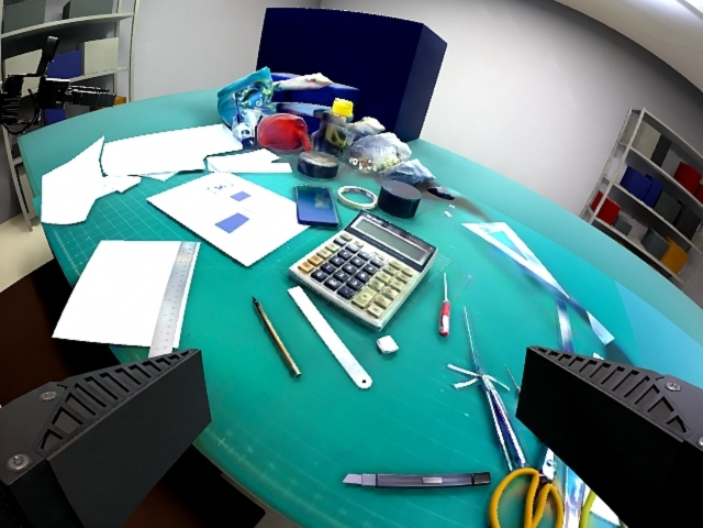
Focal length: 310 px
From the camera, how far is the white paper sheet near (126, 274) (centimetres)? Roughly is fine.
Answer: approx. 35 centimetres
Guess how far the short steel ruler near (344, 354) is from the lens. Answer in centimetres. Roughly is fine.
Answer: approx. 35 centimetres
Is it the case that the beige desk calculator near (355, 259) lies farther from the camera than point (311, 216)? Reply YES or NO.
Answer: NO
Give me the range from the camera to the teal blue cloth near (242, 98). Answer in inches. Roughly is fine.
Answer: approx. 33 inches
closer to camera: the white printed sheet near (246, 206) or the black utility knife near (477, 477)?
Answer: the black utility knife
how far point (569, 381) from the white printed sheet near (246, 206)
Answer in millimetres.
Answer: approx. 574 millimetres
